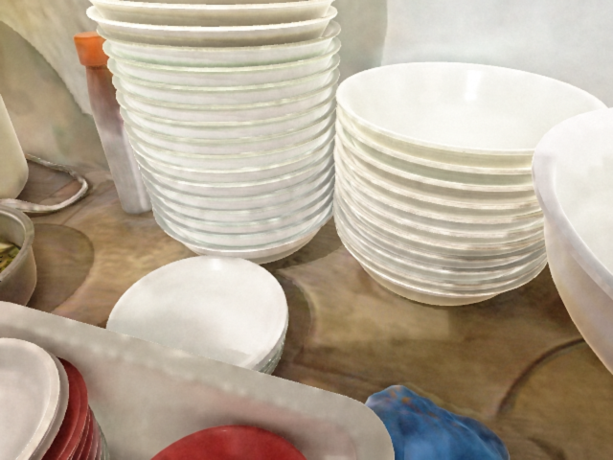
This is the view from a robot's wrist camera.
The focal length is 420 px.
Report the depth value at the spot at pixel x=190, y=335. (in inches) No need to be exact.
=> The spot at pixel x=190, y=335 sits about 12 inches away.
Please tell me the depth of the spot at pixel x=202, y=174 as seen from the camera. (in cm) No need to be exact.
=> Estimated at 30 centimetres.
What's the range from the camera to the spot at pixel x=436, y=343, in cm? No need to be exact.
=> The camera is 33 centimetres from the spot at pixel x=436, y=343.
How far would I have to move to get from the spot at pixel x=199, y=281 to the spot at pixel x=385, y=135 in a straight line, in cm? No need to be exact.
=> I'd say 19 centimetres.
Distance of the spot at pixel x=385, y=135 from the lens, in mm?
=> Close to 246 millimetres.
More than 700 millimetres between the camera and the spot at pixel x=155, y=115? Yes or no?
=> no
